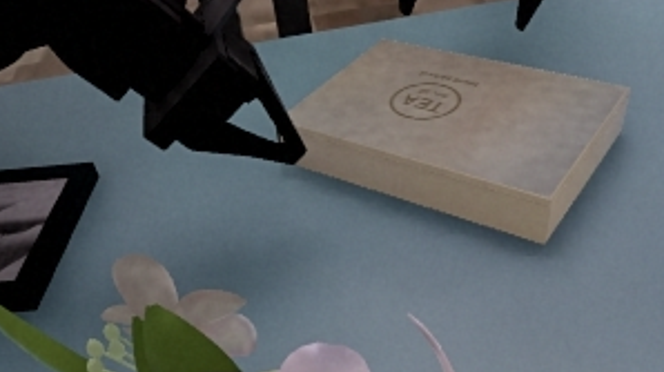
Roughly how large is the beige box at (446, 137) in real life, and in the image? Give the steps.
True size ≈ 22.9 cm
Opposite edges: (294, 106), (594, 167)
Size in the image = √((594 − 294)² + (167 − 106)²) = 306 px
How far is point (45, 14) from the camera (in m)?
0.35
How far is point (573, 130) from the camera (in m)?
0.48
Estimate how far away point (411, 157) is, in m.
0.48
